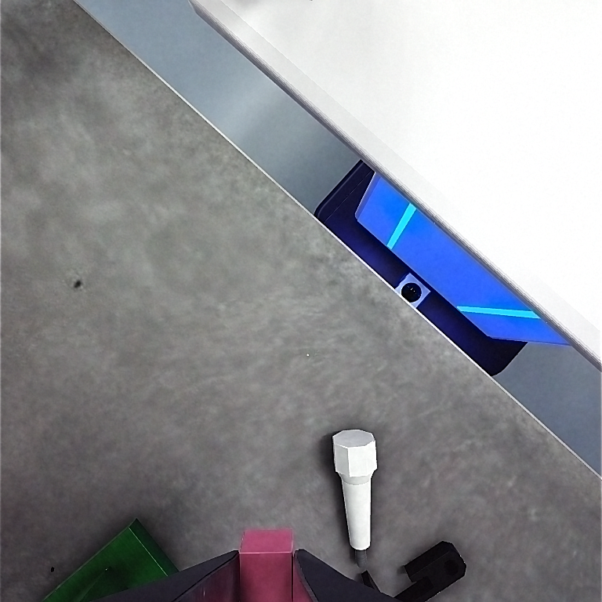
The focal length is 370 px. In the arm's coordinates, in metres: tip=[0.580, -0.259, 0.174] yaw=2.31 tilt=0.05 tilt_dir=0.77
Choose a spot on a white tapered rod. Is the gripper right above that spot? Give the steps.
White tapered rod: pixel (349, 450)
Where the gripper would land: (283, 451)
Offset right in the image: about 0.035 m
Offset up in the image: about 0.009 m
Image right, in the arm's axes = (cos(yaw), sin(yaw)) = (cos(2.31), sin(2.31)) = (-0.674, 0.739)
Image up, in the arm's axes = (-sin(yaw), cos(yaw)) = (-0.739, -0.674)
Move = offset right * image right + offset up * image up = 0.035 * (-0.674, 0.739) + 0.009 * (-0.739, -0.674) = (-0.030, 0.020) m
New position = tip + move = (0.580, -0.259) + (-0.030, 0.020) = (0.550, -0.239) m
Distance to move = sqrt((-0.030)^2 + 0.020^2) = 0.036 m
Lined up (within 0.02 m)? 0.036 >= 0.02, so no
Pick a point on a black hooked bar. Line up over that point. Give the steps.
Black hooked bar: pixel (427, 587)
Where the gripper would land: (283, 451)
Offset right in the image: about 0.079 m
Offset up in the image: about -0.069 m
Image right, in the arm's axes = (cos(yaw), sin(yaw)) = (cos(2.31), sin(2.31)) = (-0.674, 0.739)
Image up, in the arm's axes = (-sin(yaw), cos(yaw)) = (-0.739, -0.674)
Move = offset right * image right + offset up * image up = 0.079 * (-0.674, 0.739) + (-0.069) * (-0.739, -0.674) = (-0.002, 0.105) m
New position = tip + move = (0.580, -0.259) + (-0.002, 0.105) = (0.578, -0.154) m
Distance to move = sqrt((-0.002)^2 + 0.105^2) = 0.105 m
Lined up to begin with (within 0.02 m)? 0.105 >= 0.02, so no
